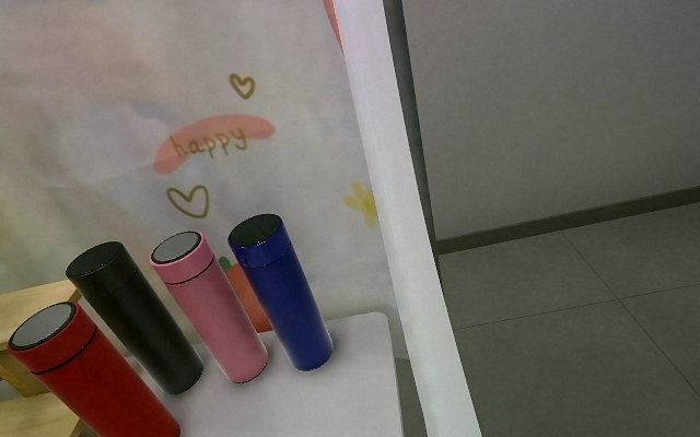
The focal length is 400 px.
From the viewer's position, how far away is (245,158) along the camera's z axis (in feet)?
1.621

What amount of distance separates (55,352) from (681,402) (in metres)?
1.410

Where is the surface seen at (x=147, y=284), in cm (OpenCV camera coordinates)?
(-25.1, 8.2, 49.0)

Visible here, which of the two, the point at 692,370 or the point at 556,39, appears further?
the point at 556,39

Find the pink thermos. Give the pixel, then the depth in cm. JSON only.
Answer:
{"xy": [240, 337], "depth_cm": 50.6}

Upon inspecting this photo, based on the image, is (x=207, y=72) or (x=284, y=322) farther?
(x=284, y=322)

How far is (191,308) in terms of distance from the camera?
460 mm

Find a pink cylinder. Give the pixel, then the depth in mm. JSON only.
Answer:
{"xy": [178, 261], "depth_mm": 426}

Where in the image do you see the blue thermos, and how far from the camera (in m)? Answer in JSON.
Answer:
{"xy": [286, 282], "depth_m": 0.449}

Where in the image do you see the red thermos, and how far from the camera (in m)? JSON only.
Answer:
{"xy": [112, 381], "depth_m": 0.409}

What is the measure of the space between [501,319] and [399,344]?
2.884ft

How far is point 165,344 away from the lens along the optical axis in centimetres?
51.1

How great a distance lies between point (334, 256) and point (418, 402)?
87.3cm

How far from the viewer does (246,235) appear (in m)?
0.433

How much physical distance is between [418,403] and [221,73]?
1138 millimetres

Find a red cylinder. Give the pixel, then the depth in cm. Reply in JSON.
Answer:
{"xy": [69, 332], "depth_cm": 37.0}

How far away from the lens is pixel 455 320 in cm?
146.1

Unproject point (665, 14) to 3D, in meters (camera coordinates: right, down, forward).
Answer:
(1.017, -0.658, 1.279)

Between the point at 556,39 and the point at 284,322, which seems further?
the point at 556,39

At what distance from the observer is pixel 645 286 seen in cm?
139.1

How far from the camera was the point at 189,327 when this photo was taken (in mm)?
654

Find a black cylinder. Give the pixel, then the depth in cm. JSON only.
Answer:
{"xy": [85, 269], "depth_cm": 43.8}

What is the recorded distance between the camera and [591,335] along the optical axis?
1.287m
